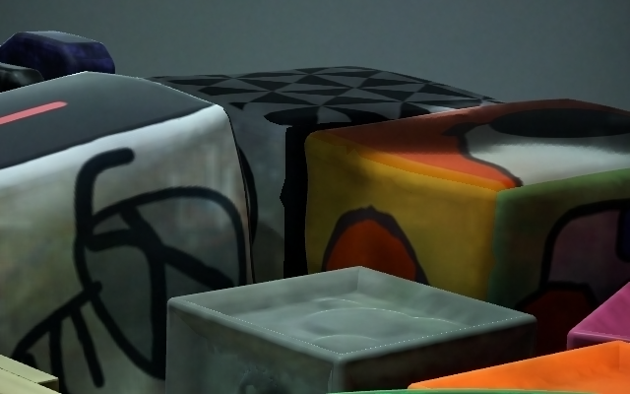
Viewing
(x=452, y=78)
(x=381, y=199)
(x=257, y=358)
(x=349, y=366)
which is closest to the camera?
(x=349, y=366)

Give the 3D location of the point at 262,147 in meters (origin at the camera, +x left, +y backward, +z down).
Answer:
(0.013, -0.458, -0.012)

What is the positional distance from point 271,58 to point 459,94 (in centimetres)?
123.9

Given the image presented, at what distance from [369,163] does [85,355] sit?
83mm

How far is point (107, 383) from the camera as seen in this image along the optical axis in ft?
1.272

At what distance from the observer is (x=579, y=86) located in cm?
152.2

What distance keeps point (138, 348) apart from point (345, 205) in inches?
2.77

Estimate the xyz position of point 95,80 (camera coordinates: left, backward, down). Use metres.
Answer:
(0.052, -0.436, -0.028)

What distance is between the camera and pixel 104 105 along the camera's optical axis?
40.5 centimetres

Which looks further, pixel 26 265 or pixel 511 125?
pixel 511 125

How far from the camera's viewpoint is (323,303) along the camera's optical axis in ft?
1.267

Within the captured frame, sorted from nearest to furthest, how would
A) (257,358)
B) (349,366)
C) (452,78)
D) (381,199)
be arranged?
(349,366) < (257,358) < (381,199) < (452,78)

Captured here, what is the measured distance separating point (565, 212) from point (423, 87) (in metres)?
0.120

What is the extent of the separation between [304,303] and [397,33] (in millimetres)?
1260

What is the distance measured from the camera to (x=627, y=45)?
1.488 m

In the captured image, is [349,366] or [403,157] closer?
[349,366]

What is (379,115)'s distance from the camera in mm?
465

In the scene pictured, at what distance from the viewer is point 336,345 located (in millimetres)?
354

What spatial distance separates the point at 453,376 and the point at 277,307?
0.069 metres

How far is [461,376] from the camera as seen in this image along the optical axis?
1.062ft

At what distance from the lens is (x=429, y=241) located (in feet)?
1.325

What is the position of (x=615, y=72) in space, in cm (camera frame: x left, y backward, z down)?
(-24.4, -149.9, -10.1)

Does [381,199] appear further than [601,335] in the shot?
Yes
